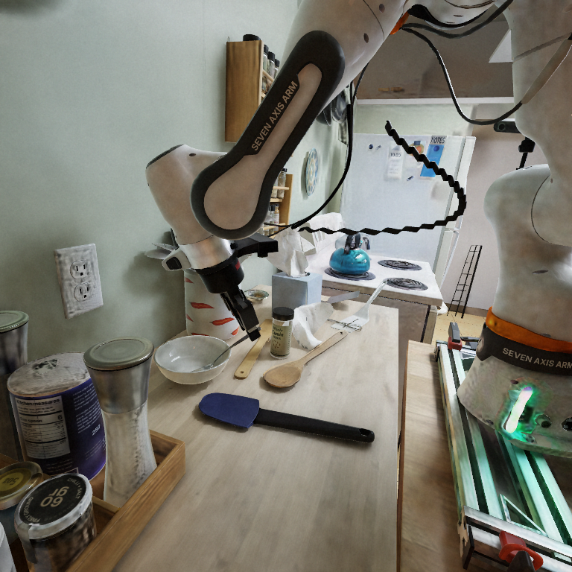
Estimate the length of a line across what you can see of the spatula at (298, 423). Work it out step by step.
Physical span ≈ 29.1 cm
Edges: (198, 403), (374, 438)
Apparent span = √((374 - 198)² + (438 - 403)²) = 179 px
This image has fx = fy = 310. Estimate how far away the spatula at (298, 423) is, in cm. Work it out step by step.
Distance from the camera = focal length × physical span / apparent span = 310 × 29.1 / 179 = 50.4 cm
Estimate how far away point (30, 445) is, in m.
0.336
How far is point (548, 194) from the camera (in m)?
0.392
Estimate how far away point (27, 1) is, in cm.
38.0
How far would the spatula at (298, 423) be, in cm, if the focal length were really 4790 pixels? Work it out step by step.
Distance from the camera = focal length × physical span / apparent span = 4790 × 29.1 / 179 = 778.7 cm
